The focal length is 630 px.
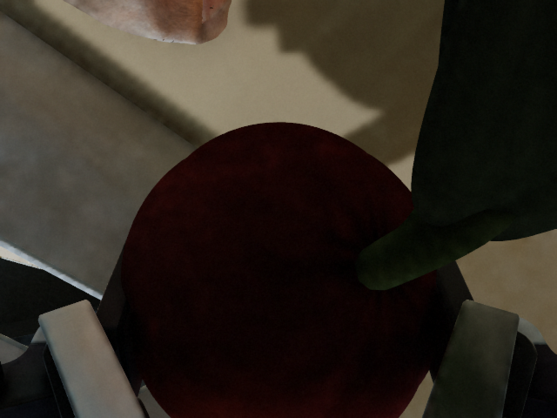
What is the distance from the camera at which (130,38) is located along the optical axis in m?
0.26

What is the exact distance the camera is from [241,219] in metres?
0.12

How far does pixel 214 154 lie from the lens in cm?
13.4

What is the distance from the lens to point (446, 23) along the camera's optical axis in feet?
0.32

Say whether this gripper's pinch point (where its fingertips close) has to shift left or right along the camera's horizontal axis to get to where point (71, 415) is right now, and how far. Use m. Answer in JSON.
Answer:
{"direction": "left", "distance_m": 0.035}

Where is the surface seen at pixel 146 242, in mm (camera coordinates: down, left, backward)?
(7, 27, -127)

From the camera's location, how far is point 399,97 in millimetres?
266

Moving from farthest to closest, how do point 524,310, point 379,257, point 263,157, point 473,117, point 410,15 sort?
point 410,15 → point 524,310 → point 263,157 → point 379,257 → point 473,117

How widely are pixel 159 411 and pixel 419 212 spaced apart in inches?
5.80

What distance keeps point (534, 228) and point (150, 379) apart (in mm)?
81

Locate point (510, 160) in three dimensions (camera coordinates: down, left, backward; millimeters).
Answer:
(-6, -28, -77)

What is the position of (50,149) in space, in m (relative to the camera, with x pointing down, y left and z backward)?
(-0.022, 0.085, -0.232)

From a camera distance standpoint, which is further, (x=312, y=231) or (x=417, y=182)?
(x=312, y=231)

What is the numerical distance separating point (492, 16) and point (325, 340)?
7.1 centimetres

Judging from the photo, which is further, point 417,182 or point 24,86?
point 24,86

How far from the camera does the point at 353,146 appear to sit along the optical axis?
0.14 meters

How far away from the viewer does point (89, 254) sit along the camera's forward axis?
0.22 metres

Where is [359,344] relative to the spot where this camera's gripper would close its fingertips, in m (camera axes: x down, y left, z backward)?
(0.014, -0.014, 0.047)

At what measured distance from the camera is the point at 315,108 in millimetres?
271

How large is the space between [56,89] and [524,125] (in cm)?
21.3

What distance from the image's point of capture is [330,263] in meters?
0.12

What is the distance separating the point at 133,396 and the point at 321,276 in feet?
0.14

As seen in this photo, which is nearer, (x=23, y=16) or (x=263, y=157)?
(x=263, y=157)

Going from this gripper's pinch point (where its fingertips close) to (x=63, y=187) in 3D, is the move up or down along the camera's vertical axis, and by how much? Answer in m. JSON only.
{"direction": "up", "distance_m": 0.020}

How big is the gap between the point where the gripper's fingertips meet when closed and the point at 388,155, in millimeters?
133

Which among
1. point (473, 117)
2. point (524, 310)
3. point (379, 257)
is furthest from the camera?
point (524, 310)
